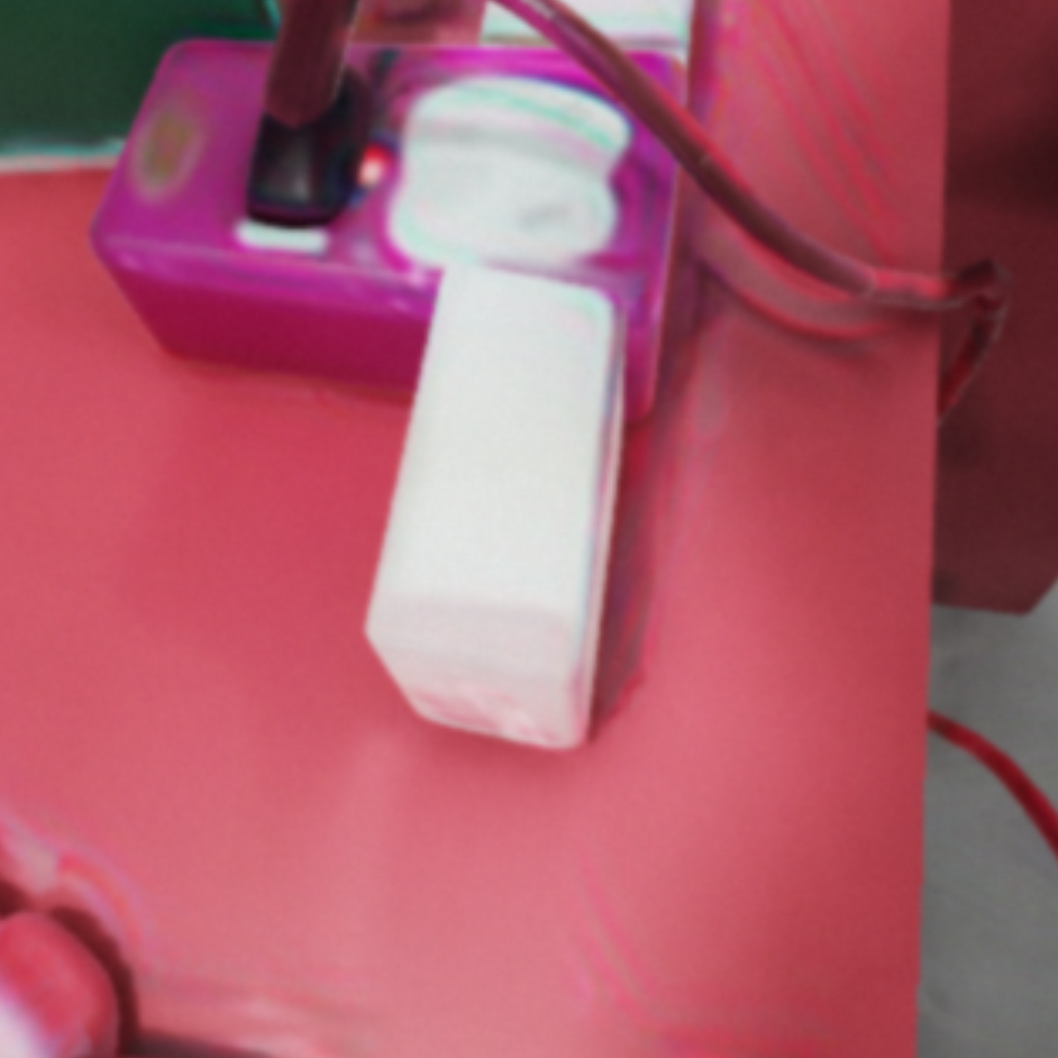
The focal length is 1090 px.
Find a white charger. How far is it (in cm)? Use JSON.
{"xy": [446, 581], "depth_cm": 14.5}
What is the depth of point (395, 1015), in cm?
17.0
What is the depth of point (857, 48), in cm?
22.8
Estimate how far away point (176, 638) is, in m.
0.194
